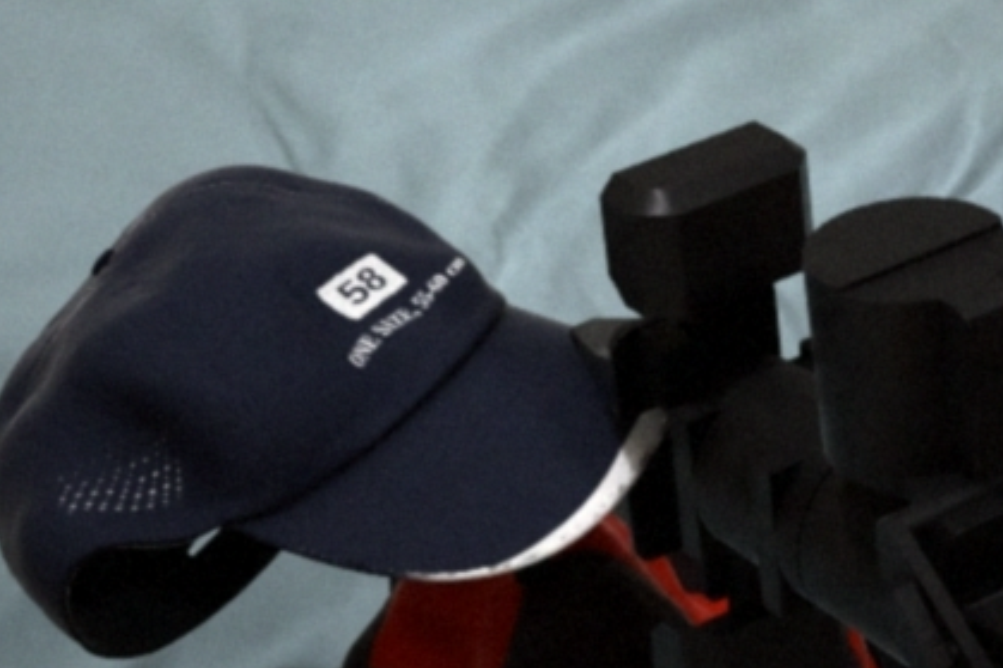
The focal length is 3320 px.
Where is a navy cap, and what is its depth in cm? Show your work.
Location: (467, 408)
Opposite edges: (141, 655), (459, 251)
Apparent span = √((459 - 141)² + (655 - 251)²) = 514 px
Real span ≈ 16.3 cm
Distance from the camera = focal length × real span / apparent span = 3320 × 16.3 / 514 = 105.3 cm
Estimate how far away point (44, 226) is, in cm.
148.0
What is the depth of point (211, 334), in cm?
101.6
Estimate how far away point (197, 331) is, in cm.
101.7
